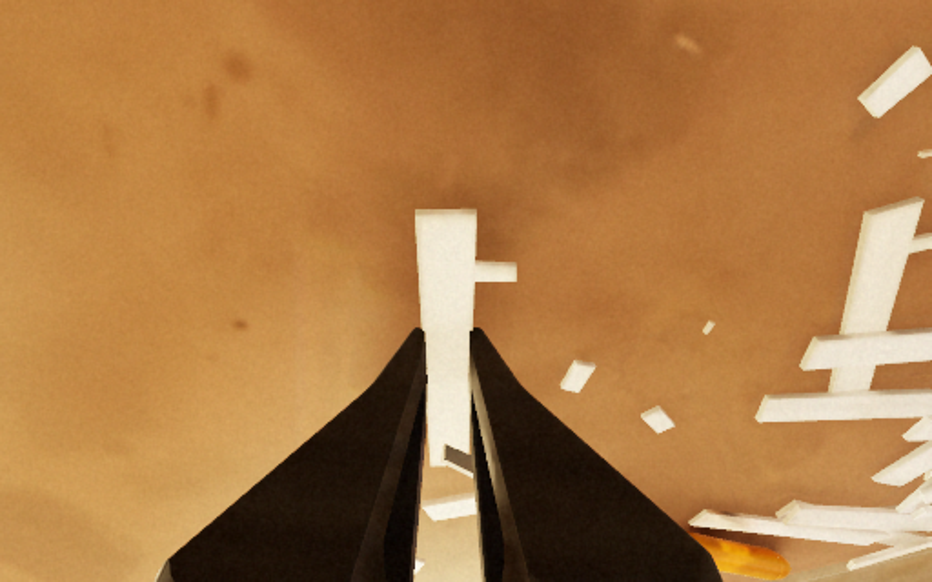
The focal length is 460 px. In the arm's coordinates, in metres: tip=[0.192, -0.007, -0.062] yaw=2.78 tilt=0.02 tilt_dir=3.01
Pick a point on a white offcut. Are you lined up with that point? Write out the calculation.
White offcut: at (880, 102)
Spot straight below the gripper: (447, 306)
Gap right in the picture ≈ 0.096 m
Gap up in the picture ≈ 0.057 m
Picture right, in the arm's axes = (cos(yaw), sin(yaw)) = (cos(2.78), sin(2.78)) = (-0.935, 0.354)
Picture up, in the arm's axes = (-sin(yaw), cos(yaw)) = (-0.354, -0.935)
Move = gap right * picture right + gap up * picture up = 0.096 * (-0.935, 0.354) + 0.057 * (-0.354, -0.935) = (-0.110, -0.019) m
New position = tip + move = (0.192, -0.007) + (-0.110, -0.019) = (0.082, -0.026) m
Length of the move = sqrt((-0.110)^2 + (-0.019)^2) = 0.112 m
Lined up (within 0.02 m)? 0.112 >= 0.02, so no
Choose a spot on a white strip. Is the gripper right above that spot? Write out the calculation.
White strip: at (800, 531)
Spot straight below the gripper: (447, 306)
Gap right in the picture ≈ 0.155 m
Gap up in the picture ≈ -0.125 m
Picture right, in the arm's axes = (cos(yaw), sin(yaw)) = (cos(2.78), sin(2.78)) = (-0.935, 0.354)
Picture up, in the arm's axes = (-sin(yaw), cos(yaw)) = (-0.354, -0.935)
Move = gap right * picture right + gap up * picture up = 0.155 * (-0.935, 0.354) + (-0.125) * (-0.354, -0.935) = (-0.101, 0.172) m
New position = tip + move = (0.192, -0.007) + (-0.101, 0.172) = (0.091, 0.165) m
Length of the move = sqrt((-0.101)^2 + 0.172^2) = 0.199 m
Lined up (within 0.02 m)? 0.199 >= 0.02, so no
